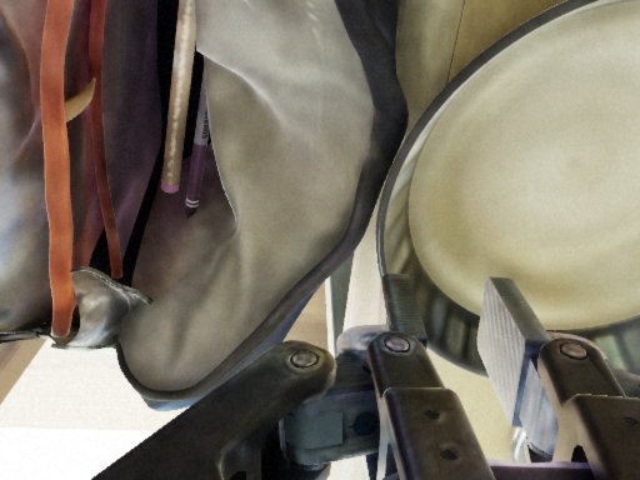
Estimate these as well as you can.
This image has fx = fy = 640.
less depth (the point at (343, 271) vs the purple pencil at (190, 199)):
The purple pencil at (190, 199).
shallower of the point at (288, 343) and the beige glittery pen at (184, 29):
The point at (288, 343).
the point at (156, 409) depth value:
0.296 m.
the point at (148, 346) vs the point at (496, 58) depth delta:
0.083 m.
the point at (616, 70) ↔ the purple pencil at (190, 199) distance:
0.233 m.
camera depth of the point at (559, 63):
0.260 m.
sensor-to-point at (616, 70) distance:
0.266 m.
